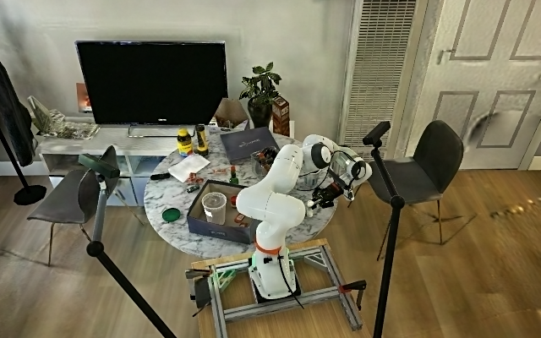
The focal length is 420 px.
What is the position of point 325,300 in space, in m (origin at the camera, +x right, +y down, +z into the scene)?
(0.218, 0.518, 1.641)

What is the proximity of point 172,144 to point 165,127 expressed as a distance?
227mm

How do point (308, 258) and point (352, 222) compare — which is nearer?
point (308, 258)

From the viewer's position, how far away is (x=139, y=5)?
266.9cm

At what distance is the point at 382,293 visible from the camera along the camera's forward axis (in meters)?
1.453

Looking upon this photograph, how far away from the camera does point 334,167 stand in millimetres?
3495

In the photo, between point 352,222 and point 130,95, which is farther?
point 352,222

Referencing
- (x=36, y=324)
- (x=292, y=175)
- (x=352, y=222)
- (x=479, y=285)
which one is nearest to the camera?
(x=292, y=175)

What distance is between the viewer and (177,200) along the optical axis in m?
2.181

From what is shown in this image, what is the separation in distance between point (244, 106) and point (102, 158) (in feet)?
3.789

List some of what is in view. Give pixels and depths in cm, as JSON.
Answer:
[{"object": "grey chair", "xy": [82, 193], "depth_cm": 230.8}, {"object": "television", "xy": [138, 97], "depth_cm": 281.3}, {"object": "clear cup", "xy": [210, 201], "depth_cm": 202.3}, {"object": "yellow capped jar", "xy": [186, 141], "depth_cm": 240.4}, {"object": "potted plant", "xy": [262, 101], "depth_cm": 266.7}]

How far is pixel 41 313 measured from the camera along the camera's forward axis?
8.201 feet

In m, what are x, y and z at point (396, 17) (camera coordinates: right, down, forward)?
(0.780, -0.942, 2.585)

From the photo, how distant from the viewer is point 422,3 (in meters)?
2.684

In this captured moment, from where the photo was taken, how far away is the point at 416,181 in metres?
2.729

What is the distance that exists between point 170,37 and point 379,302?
2.181 metres

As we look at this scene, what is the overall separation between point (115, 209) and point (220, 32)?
60.95 inches

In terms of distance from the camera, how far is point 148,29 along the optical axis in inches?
108.87
